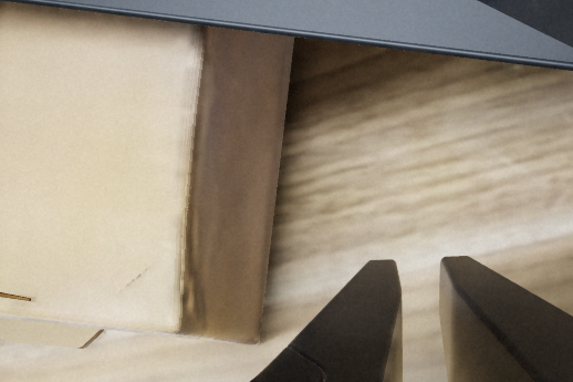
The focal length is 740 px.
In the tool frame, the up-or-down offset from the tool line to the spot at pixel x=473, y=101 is 0.7 cm up.
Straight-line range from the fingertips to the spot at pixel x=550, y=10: 4.4 cm.
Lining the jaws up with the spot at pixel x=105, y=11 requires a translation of 4.9 cm to the left and 3.7 cm up.
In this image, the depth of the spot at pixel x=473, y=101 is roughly 18.8 cm.
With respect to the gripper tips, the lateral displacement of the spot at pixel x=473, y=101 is 2.2 cm to the right.
